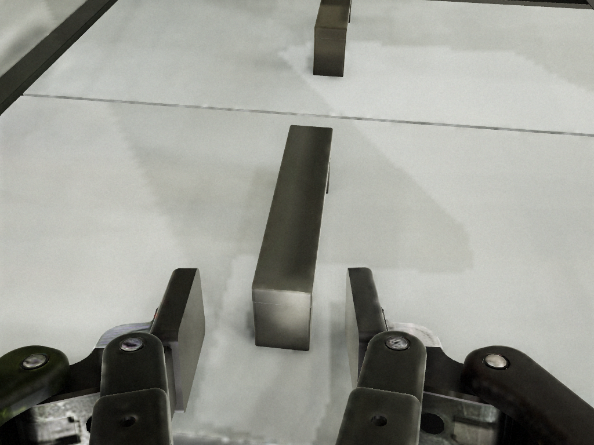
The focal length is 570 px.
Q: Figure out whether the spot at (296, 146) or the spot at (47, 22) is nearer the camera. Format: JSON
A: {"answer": "spot at (296, 146)"}
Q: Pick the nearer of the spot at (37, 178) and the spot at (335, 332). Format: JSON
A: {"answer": "spot at (335, 332)"}
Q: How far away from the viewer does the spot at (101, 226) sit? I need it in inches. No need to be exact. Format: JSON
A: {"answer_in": 8}
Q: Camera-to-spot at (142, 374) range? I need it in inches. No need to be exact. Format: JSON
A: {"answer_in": 4}
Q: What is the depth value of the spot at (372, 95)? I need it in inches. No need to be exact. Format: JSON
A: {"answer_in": 11}
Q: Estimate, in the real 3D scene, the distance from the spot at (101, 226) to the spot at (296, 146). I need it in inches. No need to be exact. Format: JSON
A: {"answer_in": 3}
